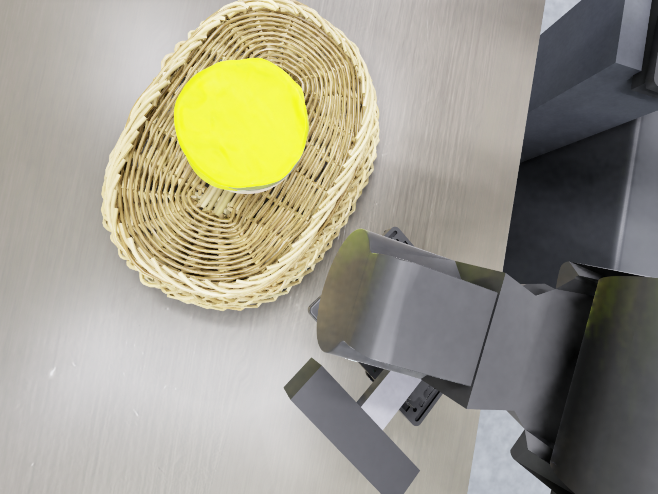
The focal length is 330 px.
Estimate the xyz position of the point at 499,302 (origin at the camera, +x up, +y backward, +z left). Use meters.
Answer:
(-0.020, -0.117, -0.061)

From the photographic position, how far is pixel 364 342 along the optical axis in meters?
0.111

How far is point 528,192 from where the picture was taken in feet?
2.367

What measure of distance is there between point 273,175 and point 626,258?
57.7 cm

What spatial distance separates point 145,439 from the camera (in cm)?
31.7

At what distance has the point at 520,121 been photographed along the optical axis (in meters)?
0.384

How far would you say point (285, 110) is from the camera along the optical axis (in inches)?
9.13

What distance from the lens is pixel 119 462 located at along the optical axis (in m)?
0.313

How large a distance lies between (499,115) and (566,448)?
1.225 ft

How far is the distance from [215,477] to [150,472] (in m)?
0.062

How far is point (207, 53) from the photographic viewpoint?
0.868 feet

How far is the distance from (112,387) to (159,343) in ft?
0.192

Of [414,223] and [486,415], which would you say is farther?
[486,415]

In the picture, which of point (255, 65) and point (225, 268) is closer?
point (255, 65)

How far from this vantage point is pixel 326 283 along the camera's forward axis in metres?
0.170

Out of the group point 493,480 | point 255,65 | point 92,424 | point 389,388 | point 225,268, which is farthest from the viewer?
point 493,480

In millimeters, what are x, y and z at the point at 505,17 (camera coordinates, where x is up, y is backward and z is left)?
(270, -384, -208)
